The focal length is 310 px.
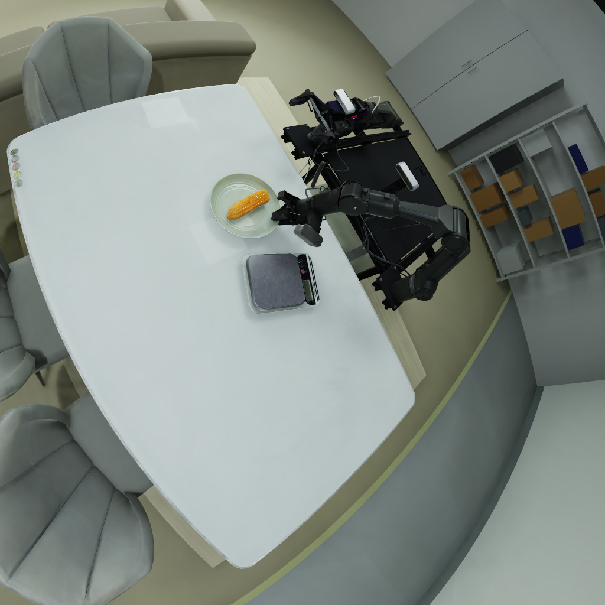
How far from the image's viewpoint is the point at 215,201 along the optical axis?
728 millimetres

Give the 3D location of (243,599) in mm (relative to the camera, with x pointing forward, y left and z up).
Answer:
(1108, 327, -1653)

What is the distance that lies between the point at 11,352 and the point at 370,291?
1894 millimetres

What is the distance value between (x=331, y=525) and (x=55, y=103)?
7.620 ft

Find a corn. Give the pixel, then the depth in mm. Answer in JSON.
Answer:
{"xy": [252, 200], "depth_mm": 736}

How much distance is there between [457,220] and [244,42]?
1.226 m

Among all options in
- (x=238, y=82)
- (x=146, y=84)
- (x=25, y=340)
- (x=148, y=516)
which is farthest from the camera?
(x=238, y=82)

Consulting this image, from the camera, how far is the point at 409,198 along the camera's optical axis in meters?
1.236

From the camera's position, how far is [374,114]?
0.867 metres

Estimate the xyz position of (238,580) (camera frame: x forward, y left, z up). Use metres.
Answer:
(1.140, 0.340, -1.490)

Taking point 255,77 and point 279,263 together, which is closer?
point 279,263

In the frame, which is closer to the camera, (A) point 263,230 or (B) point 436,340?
(A) point 263,230

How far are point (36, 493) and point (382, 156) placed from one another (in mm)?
1634

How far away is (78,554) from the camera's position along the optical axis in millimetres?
376

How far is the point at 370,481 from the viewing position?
5.567ft

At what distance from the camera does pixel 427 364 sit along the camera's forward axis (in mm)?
2174

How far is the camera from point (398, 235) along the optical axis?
1.129 m

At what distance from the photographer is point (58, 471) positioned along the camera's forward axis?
0.513 m
